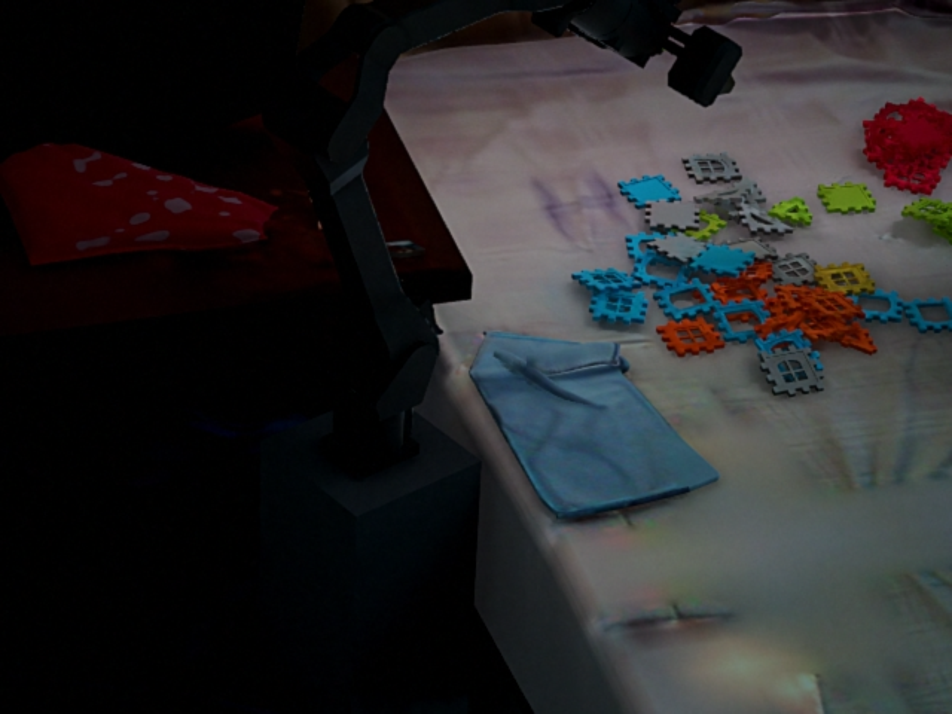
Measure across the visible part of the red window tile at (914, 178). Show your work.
Real size ≈ 5.8 cm
Endpoints: (883, 176), (940, 181)
Apparent size = √((940 − 883)² + (181 − 176)²) = 57 px
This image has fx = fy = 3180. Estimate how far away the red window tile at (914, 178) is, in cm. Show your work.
Depth = focal length × real size ÷ apparent size = 3180 × 5.8 ÷ 57 = 323.6 cm
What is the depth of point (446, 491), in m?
2.801
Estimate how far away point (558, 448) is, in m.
2.817
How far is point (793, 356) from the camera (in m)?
2.942
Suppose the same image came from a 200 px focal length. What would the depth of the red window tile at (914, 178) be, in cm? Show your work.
Depth = focal length × real size ÷ apparent size = 200 × 5.8 ÷ 57 = 20.4 cm
